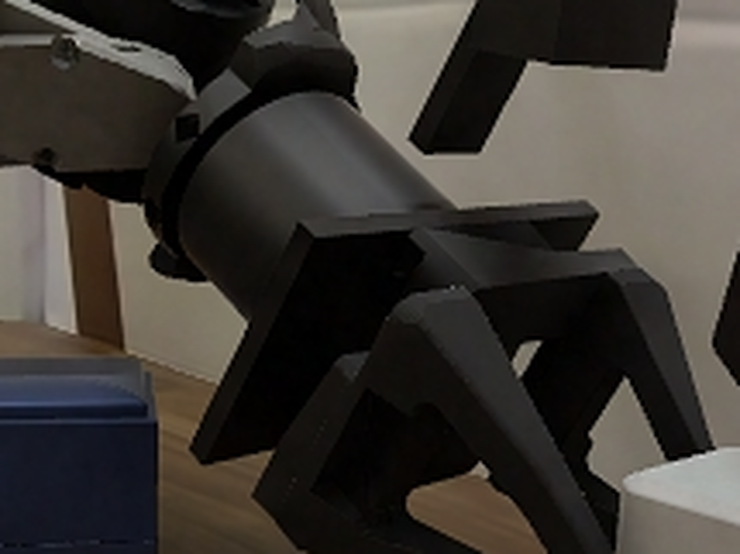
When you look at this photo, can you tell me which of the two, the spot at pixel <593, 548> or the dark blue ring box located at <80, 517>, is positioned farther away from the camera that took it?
the dark blue ring box located at <80, 517>
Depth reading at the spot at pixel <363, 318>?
33.6 centimetres
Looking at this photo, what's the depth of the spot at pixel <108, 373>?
40.0 centimetres
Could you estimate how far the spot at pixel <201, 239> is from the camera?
36.4 centimetres
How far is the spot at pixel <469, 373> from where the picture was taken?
29.1 centimetres
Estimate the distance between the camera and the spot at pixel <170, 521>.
45.0 centimetres
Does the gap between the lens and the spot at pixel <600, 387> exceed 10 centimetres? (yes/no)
yes
